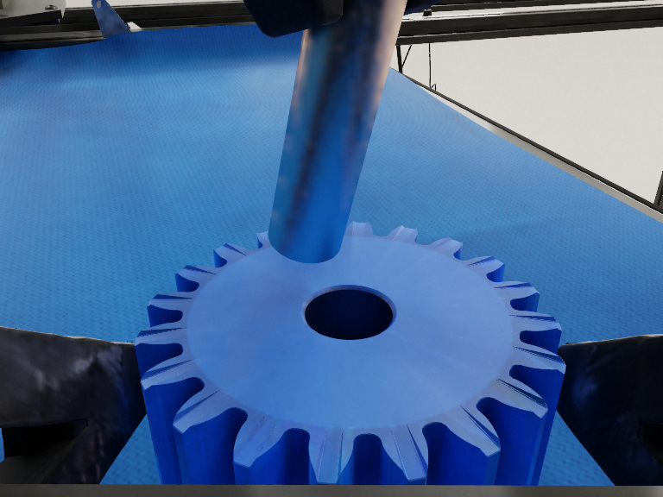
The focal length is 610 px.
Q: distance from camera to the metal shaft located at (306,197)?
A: 9 cm
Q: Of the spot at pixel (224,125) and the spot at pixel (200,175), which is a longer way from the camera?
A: the spot at pixel (224,125)
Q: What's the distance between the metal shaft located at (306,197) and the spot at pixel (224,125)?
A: 26 cm
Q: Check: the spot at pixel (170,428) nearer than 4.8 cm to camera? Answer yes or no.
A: no
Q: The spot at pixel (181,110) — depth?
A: 35 cm
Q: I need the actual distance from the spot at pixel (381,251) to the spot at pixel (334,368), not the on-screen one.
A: 3 cm
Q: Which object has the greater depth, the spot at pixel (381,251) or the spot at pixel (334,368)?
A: the spot at pixel (381,251)
